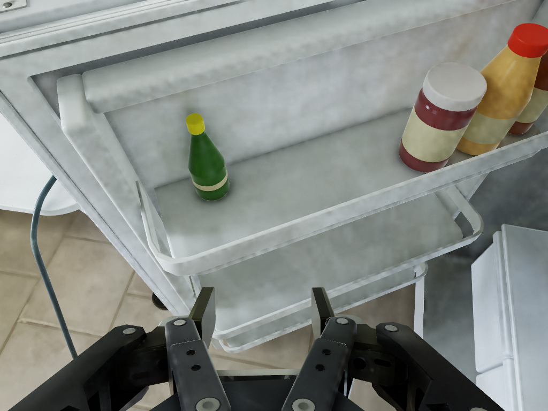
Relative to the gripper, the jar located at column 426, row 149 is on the right.
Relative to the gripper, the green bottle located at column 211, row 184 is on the left.
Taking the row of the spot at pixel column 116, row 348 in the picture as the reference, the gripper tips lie above it.
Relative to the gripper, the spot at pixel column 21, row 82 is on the left.
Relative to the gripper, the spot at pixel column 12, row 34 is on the left.
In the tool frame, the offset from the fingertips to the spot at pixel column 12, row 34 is 19.7 centimetres to the left, 16.2 centimetres up and 12.6 centimetres forward.
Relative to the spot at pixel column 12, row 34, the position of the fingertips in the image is lower.
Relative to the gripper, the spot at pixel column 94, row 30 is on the left.
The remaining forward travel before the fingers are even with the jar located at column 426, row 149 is 28.3 centimetres.
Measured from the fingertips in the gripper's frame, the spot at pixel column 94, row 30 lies 13.7 centimetres to the left, 16.6 centimetres up and 13.5 centimetres forward.
